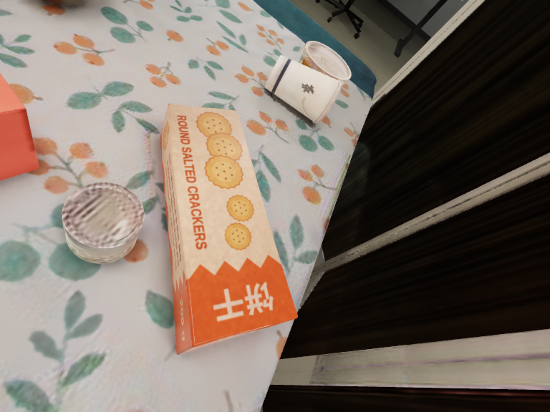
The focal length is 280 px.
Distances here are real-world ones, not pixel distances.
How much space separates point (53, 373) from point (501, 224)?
74.9cm

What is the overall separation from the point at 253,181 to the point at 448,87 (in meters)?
0.87

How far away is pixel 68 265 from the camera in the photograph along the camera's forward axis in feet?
0.65

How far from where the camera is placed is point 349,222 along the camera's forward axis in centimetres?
111.5

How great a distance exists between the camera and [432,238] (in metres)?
0.78

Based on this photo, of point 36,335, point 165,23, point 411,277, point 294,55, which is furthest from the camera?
point 411,277

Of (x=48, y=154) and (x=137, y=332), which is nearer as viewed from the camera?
(x=137, y=332)

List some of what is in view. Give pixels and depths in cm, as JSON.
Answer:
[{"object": "small clear jar", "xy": [105, 260], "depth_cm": 20.4}, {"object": "white paper cup", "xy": [311, 97], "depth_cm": 43.0}, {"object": "cracker box", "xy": [208, 243], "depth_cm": 21.2}]

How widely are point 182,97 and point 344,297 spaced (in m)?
0.72

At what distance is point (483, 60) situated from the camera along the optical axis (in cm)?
82.4

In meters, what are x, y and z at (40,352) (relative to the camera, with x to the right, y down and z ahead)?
(-0.154, 0.096, 0.167)

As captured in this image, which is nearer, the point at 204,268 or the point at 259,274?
the point at 204,268

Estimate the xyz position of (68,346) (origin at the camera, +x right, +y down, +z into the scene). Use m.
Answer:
(-0.142, 0.096, 0.176)

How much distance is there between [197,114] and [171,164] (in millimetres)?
70

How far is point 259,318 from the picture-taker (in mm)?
205

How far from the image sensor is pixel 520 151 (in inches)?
28.05

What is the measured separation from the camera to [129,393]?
18.3 centimetres

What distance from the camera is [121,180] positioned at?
0.830 ft
